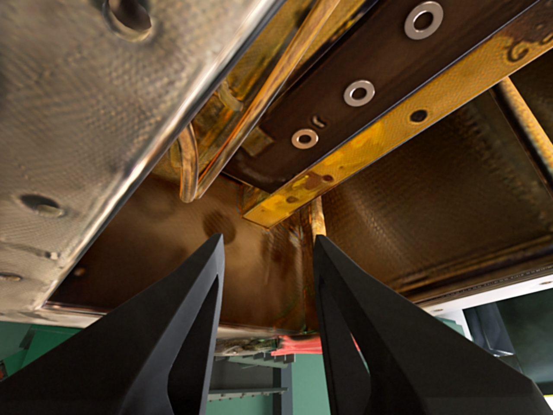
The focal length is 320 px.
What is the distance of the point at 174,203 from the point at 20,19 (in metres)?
0.29

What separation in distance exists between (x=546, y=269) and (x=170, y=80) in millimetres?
288

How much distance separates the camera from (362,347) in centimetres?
6.6

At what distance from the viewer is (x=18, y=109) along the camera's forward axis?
87mm

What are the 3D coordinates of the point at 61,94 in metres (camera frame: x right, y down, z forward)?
(-0.056, -0.029, 0.084)

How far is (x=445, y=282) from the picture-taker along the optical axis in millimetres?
292

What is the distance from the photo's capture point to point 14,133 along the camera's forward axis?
9.4 cm

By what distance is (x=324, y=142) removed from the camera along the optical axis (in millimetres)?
297

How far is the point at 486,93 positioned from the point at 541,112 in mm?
60

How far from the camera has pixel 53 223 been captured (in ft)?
0.45

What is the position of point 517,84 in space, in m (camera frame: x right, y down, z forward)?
(0.231, -0.118, 0.309)

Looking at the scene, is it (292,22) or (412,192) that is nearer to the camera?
(292,22)

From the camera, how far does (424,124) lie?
0.29 meters

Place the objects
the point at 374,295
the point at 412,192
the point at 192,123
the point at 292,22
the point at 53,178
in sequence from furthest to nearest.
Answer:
the point at 412,192 → the point at 192,123 → the point at 292,22 → the point at 53,178 → the point at 374,295

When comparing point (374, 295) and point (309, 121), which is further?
point (309, 121)

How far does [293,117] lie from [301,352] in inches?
10.89

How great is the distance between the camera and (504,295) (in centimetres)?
28.2
